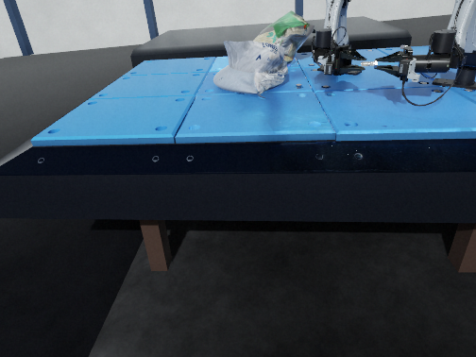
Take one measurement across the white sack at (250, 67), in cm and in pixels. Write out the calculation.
Real size ≈ 26.0 cm
Endpoints: (228, 63), (287, 74)
Size in pixels = √((287 - 228)² + (74 - 63)²) = 60 px
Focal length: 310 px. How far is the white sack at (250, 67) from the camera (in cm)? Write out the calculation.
Distance from the camera = focal length · real size / size in pixels = 310 · 26.0 / 60 = 134.3 cm
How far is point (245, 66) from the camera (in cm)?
129.1
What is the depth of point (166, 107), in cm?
124.8
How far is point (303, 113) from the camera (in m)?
1.085
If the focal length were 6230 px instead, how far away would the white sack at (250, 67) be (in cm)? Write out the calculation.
Distance from the camera = focal length · real size / size in pixels = 6230 · 26.0 / 60 = 2699.7 cm
